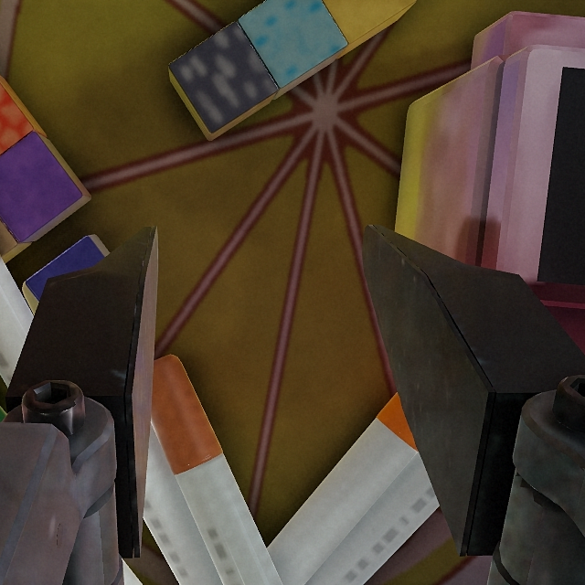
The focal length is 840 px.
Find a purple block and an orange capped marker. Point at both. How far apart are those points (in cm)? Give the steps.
Purple block: at (20, 175), depth ~ 20.4 cm
Orange capped marker: at (296, 553), depth ~ 21.9 cm
Difference across the image ~ 11.9 cm
Depth difference = 21.9 - 20.4 = 1.5 cm
Total distance = sqrt(difference across the image**2 + depth difference**2) = sqrt(11.9**2 + 1.5**2) = 12.0 cm
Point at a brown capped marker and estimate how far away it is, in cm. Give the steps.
Position in the image: (232, 550)
Edge pixels: (203, 540), (253, 518)
Size in pixels = sqrt((253 - 203)**2 + (540 - 518)**2) = 55 px
True size ~ 1.4 cm
Depth = focal length * true size / size in pixels = 840 * 1.4 / 55 = 21.4 cm
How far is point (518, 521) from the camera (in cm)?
7.5
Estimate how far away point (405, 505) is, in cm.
21.8
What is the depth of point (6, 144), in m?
0.20
